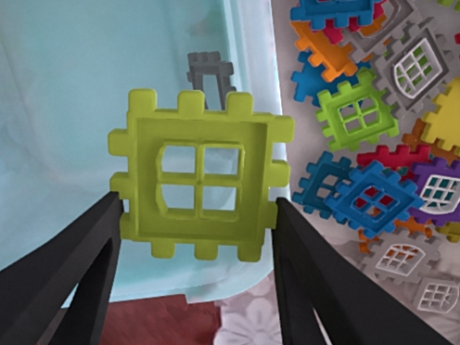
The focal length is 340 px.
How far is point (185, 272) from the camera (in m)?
0.17
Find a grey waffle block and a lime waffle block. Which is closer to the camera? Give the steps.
Grey waffle block: at (403, 238), depth ≈ 26.9 cm
Lime waffle block: at (155, 138), depth ≈ 10.4 cm
Compare the depths: 10.4 < 26.9
Answer: lime waffle block
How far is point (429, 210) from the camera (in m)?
0.26
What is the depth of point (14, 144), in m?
0.24
